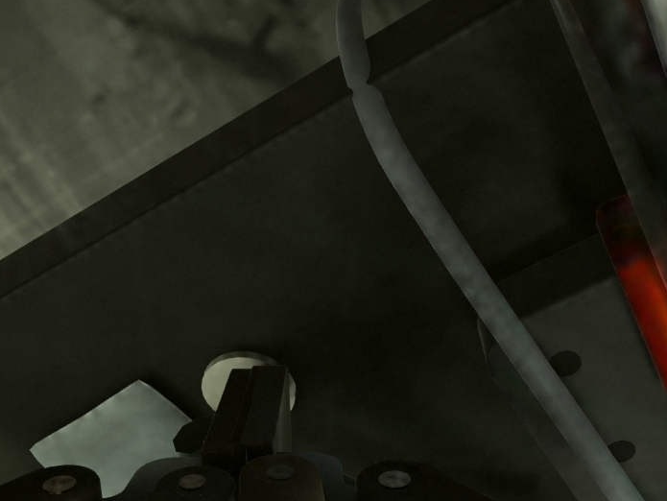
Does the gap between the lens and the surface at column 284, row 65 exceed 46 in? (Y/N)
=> N
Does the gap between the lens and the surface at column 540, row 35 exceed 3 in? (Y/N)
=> Y
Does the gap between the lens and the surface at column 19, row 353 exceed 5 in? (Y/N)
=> Y
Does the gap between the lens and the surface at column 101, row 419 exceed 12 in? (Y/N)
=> N
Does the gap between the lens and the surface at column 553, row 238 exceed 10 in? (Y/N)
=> N
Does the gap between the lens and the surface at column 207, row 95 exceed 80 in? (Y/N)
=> N
